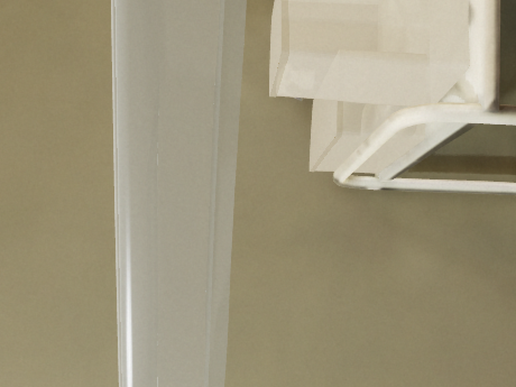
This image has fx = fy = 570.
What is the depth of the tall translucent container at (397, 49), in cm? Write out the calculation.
Real size ≈ 19.4 cm
Edge pixels: (289, 32), (468, 43)
Size in pixels = √((468 − 289)² + (43 − 32)²) = 179 px
Distance = focal length × real size / size in pixels = 570 × 19.4 / 179 = 61.8 cm
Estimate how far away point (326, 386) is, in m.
0.953
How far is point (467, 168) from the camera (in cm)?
97.1
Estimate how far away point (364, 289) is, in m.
0.960
